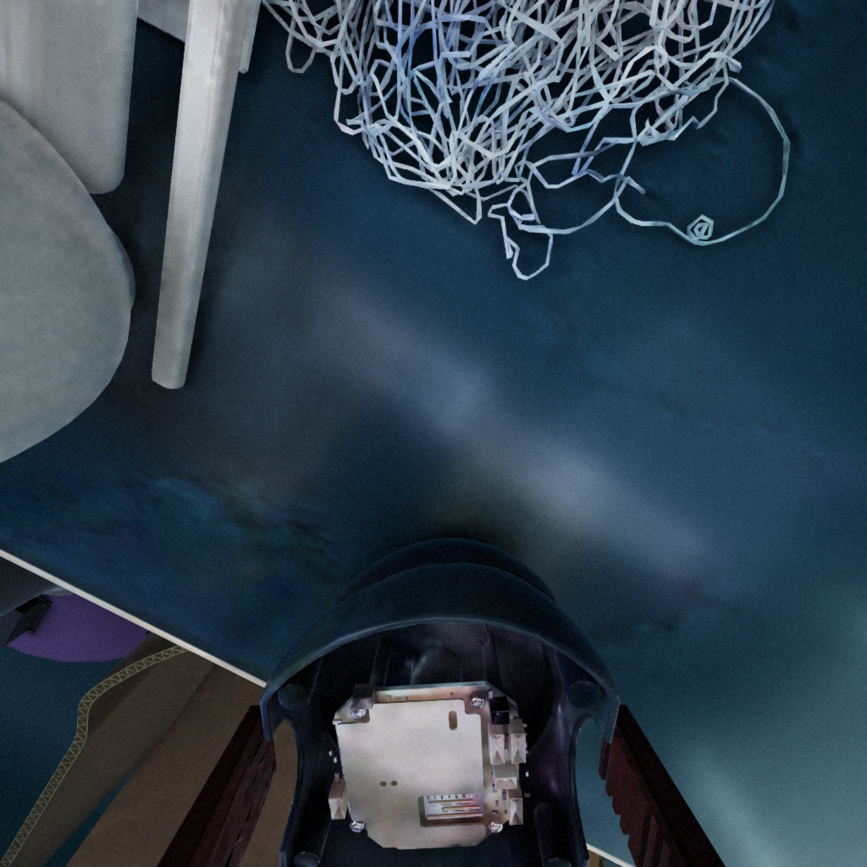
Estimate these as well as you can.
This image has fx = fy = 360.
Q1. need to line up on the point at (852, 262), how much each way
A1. Right 6.6 in; up 5.7 in.

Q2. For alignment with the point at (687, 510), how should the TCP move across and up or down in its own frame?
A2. Right 4.6 in; up 1.4 in.

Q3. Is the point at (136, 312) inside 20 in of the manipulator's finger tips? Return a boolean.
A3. True

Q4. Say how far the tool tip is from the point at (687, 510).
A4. 5.6 in.

